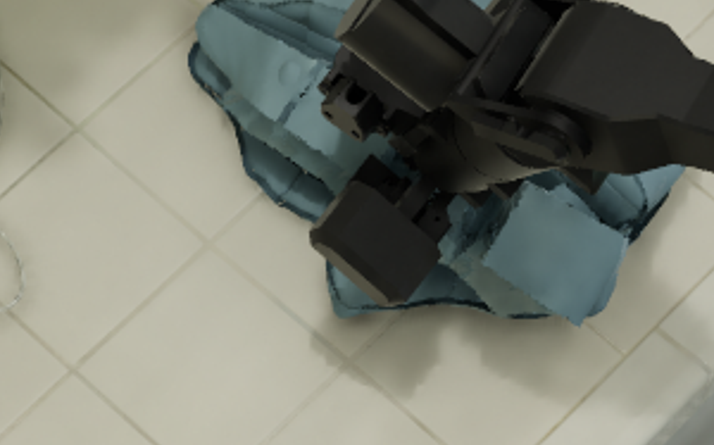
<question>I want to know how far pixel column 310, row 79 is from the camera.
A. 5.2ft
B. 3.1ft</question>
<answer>A</answer>
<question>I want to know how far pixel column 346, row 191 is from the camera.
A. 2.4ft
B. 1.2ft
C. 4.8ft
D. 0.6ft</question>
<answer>C</answer>
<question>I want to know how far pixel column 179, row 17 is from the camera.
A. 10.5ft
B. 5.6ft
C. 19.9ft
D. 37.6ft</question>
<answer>B</answer>
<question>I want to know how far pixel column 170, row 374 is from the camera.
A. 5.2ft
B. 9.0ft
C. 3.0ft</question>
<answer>A</answer>
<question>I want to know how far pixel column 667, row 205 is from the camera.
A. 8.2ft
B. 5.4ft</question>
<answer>B</answer>
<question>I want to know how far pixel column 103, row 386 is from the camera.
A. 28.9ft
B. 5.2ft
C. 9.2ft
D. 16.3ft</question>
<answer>B</answer>
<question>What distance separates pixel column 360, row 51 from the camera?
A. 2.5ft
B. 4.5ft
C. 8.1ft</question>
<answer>B</answer>
